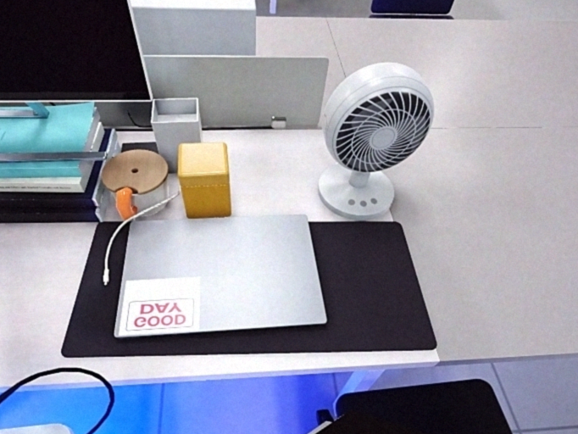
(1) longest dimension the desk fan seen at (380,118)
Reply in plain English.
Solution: Around 11.0 in, longest side.
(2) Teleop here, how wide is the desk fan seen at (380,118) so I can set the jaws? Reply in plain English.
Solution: Best guess: 6.8 in.
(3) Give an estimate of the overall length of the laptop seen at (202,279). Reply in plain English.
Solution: Estimated 13.3 in.
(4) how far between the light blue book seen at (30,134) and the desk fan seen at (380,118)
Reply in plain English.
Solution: Estimated: 25.5 in.
